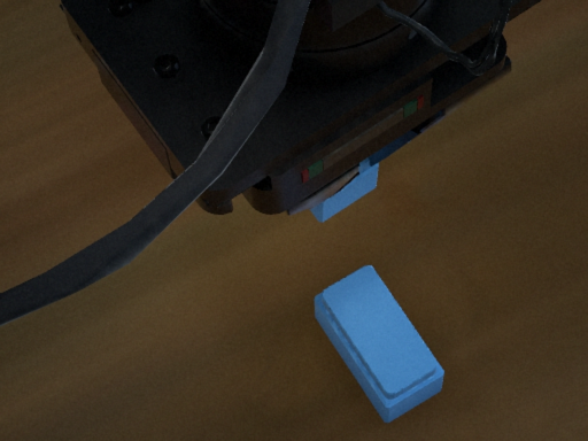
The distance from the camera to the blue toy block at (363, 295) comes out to forty-seven centimetres.
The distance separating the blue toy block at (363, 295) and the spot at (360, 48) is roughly fourteen centimetres.
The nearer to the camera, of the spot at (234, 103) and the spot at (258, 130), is the spot at (234, 103).
